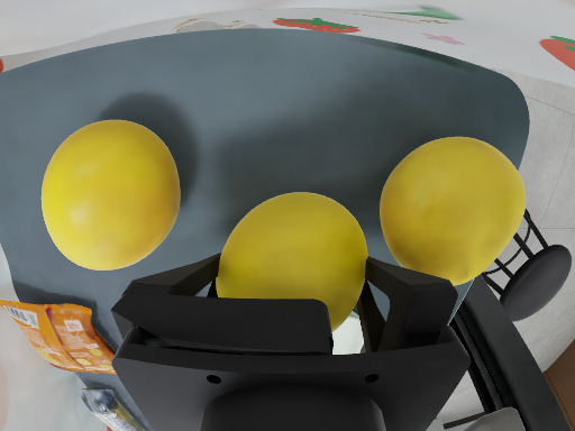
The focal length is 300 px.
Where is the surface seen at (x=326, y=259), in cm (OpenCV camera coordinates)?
(1.6, 1.9, 12.5)

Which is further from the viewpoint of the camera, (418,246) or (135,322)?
(418,246)

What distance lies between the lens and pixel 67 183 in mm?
104

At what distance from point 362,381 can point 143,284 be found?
0.076 meters

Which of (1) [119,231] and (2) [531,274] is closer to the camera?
(1) [119,231]

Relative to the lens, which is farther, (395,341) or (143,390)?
(395,341)

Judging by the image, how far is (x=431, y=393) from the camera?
0.071 m

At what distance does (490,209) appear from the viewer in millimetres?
111

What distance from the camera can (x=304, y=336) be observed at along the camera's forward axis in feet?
0.245

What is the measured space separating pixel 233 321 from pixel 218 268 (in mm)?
68

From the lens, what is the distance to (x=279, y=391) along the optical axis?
0.209 ft

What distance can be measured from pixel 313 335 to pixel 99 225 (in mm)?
103

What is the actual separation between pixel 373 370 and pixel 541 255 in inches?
36.68

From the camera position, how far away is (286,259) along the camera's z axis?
123mm

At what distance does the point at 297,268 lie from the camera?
12.2 centimetres

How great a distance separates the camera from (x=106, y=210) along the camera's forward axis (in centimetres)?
11.4

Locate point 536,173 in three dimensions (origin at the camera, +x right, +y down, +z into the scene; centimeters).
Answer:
(110.5, -18.7, 98.6)
